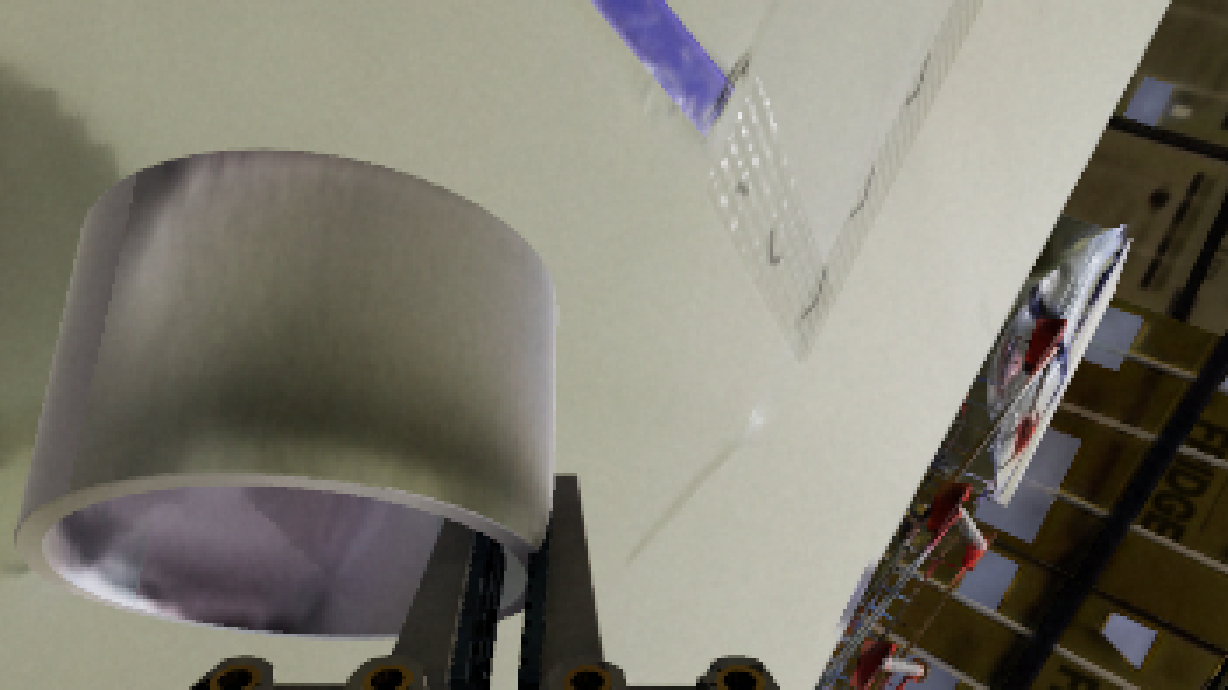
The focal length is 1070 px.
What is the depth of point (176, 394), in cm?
14.5
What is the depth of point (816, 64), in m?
0.522
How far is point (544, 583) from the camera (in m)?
0.158
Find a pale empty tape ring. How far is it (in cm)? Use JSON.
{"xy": [211, 355], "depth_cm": 14.7}
